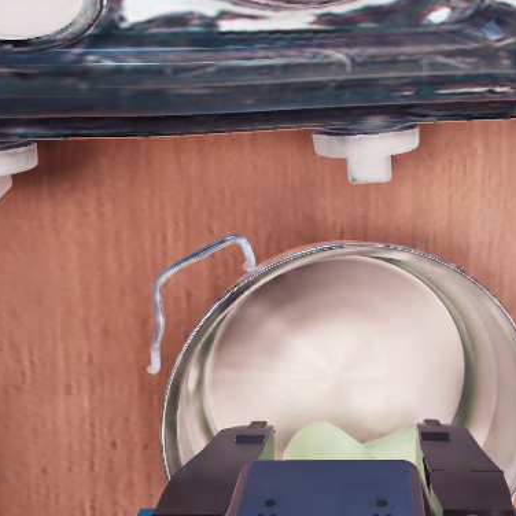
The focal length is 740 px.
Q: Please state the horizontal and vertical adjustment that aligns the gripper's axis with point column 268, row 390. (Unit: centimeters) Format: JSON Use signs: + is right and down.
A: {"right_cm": -2.3, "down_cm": -0.3}
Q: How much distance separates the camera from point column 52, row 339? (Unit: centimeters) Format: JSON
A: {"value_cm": 20.0}
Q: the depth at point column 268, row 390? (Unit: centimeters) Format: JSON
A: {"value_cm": 21.4}
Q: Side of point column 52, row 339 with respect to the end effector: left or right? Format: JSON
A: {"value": "left"}
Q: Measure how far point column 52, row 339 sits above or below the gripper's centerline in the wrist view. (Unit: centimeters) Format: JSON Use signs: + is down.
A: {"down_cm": -2.3}
